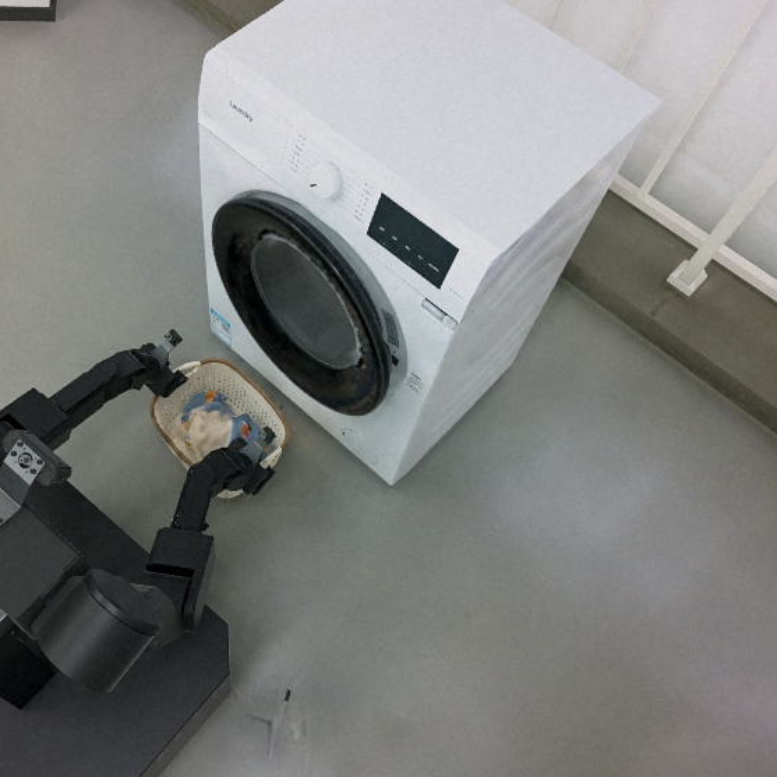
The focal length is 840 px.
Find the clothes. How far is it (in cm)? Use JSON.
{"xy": [207, 413], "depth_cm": 189.2}
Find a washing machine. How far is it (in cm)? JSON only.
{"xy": [396, 141], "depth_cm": 131.3}
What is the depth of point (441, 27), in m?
1.444
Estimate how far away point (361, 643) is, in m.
1.791
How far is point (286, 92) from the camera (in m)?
1.347
